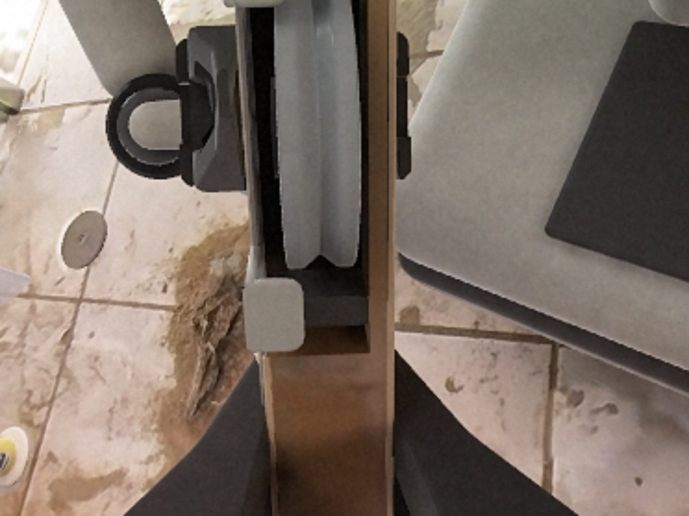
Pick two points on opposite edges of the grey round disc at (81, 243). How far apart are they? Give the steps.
Physical span ≈ 8.4 cm
Edge pixels: (69, 268), (98, 211)
Span in the image = √((98 - 69)² + (268 - 211)²) = 64 px
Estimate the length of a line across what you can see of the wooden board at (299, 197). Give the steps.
Physical span ≈ 1.7 cm
Edge pixels: (248, 197), (395, 197)
Span in the image = 395 - 248 = 147 px
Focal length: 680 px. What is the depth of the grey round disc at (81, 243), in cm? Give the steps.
Distance from the camera = focal length × physical span / span in the image = 680 × 8.4 / 64 = 89.2 cm
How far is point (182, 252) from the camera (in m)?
0.83
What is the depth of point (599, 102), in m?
0.42
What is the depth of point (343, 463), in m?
0.08
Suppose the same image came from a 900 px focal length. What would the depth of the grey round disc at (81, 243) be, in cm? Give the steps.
Distance from the camera = focal length × physical span / span in the image = 900 × 8.4 / 64 = 118.1 cm
